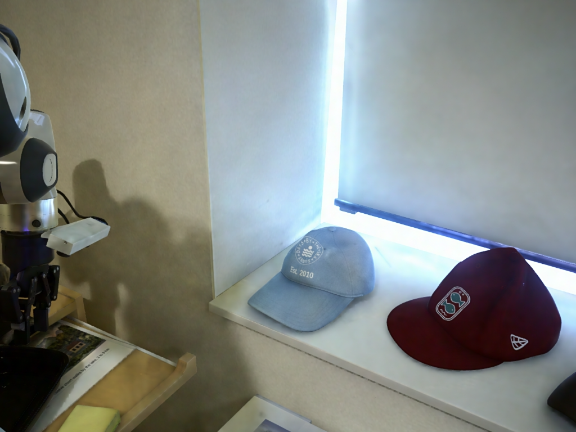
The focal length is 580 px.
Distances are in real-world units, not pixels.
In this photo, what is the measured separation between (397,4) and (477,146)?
295 millimetres

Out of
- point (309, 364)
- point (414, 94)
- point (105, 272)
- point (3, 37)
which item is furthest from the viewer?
point (105, 272)

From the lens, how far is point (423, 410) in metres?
0.832

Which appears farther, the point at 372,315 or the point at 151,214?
the point at 151,214

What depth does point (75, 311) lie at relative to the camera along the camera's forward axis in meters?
1.084

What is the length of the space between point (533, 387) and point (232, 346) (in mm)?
494

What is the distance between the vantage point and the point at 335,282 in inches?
37.99

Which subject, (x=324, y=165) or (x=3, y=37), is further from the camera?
(x=324, y=165)

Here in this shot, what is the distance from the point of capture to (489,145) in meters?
1.036

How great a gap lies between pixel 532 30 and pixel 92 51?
72.0 cm

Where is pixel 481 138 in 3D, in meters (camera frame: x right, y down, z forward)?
(0.349, -0.140, 1.040)

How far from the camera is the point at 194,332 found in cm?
107.7

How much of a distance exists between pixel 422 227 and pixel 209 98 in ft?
1.756

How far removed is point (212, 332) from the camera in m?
1.046

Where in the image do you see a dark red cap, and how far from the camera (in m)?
(499, 286), 0.890 m

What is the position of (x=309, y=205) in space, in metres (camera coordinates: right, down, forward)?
(0.045, -0.023, 1.211)

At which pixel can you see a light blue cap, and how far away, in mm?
(322, 286), 961 mm

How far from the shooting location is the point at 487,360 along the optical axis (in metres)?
0.849

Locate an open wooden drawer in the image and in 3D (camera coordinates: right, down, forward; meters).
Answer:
(153, 386), at (-0.214, 0.271, 0.916)

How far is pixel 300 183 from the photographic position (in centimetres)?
115.5
